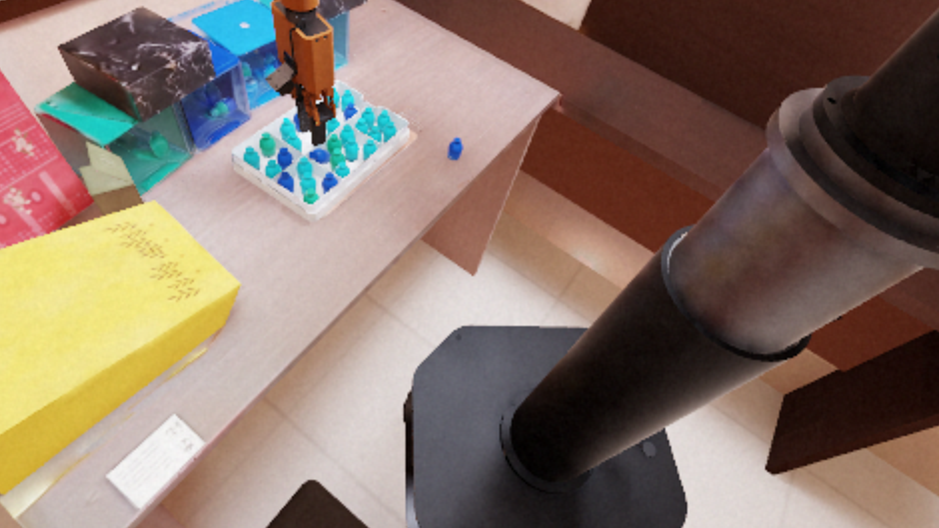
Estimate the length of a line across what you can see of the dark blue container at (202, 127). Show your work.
True size ≈ 16.6 cm
Edges: (190, 151), (239, 59)
Size in the image = √((239 − 190)² + (151 − 59)²) = 104 px
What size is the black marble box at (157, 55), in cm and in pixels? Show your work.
True size ≈ 16.3 cm
Edges: (88, 90), (197, 36)
Size in the image = √((197 − 88)² + (90 − 36)²) = 122 px
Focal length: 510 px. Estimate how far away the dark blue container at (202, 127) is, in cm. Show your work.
Distance from the camera = focal length × true size ÷ size in the image = 510 × 16.6 ÷ 104 = 81.4 cm
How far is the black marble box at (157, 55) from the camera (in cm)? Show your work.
Distance from the camera = focal length × true size ÷ size in the image = 510 × 16.3 ÷ 122 = 68.1 cm
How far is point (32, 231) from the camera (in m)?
0.668
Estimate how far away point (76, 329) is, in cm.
53.7
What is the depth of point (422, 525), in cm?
84.7
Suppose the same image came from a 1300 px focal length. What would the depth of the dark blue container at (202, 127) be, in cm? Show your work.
Distance from the camera = focal length × true size ÷ size in the image = 1300 × 16.6 ÷ 104 = 207.5 cm
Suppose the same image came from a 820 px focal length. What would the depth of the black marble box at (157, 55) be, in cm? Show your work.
Distance from the camera = focal length × true size ÷ size in the image = 820 × 16.3 ÷ 122 = 109.6 cm
